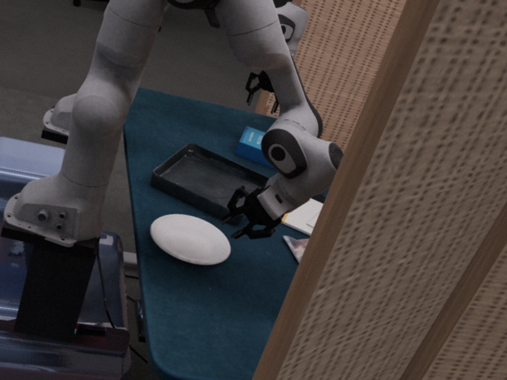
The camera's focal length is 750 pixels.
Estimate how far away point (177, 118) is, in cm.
249.3
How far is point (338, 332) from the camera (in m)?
1.088
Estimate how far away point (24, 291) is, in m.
1.751
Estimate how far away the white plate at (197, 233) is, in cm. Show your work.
Actual size: about 20.6 cm
Opposite edges: (151, 226), (230, 252)
Apparent size = sqrt((230 - 151)^2 + (252 - 226)^2) = 83 px
Distance = focal length * actual size / apparent size = 750 * 20.6 / 83 = 186.1 cm
